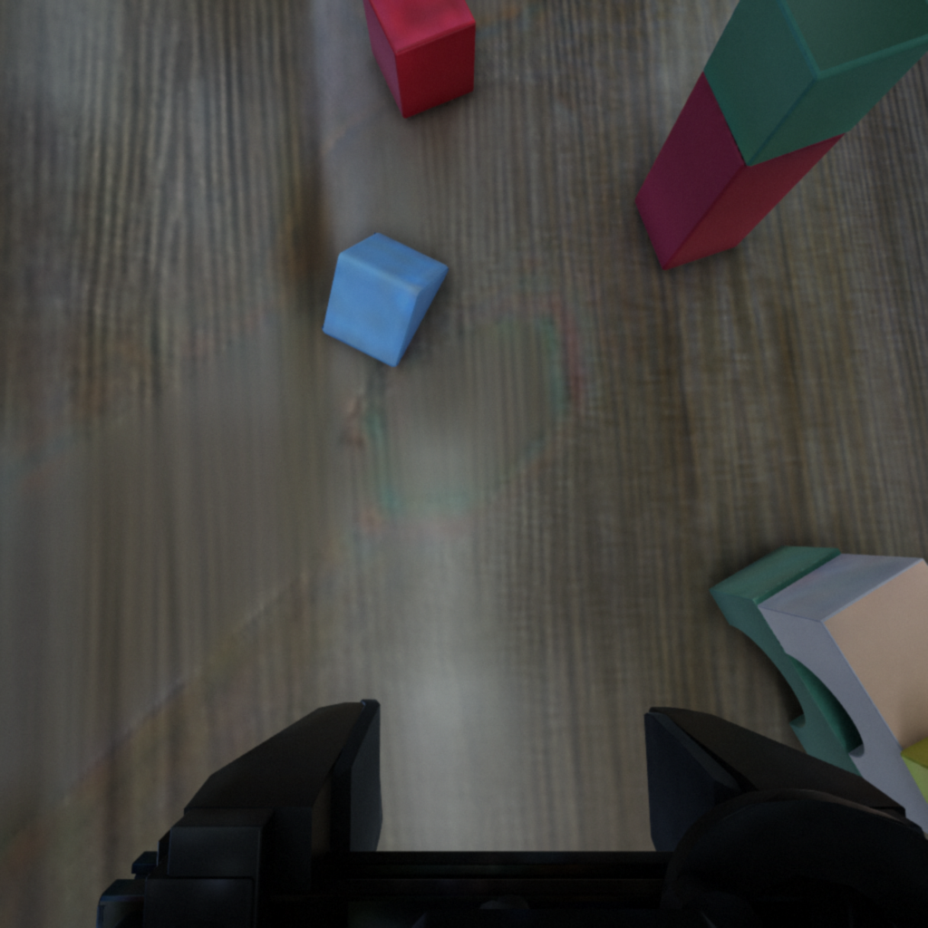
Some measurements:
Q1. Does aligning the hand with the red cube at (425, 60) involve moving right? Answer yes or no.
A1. No.

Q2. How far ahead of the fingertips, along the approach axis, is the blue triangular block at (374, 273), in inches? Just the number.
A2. 2.3

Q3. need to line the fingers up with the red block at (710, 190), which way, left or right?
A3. right

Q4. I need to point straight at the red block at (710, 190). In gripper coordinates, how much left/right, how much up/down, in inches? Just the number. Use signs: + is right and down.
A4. +2.4, -5.6

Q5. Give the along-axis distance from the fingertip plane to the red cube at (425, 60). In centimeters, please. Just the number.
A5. 5.6

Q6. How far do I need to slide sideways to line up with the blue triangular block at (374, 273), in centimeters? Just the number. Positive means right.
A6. -3.8

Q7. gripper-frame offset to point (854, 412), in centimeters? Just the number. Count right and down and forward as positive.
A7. +12.7, -8.7, +8.1

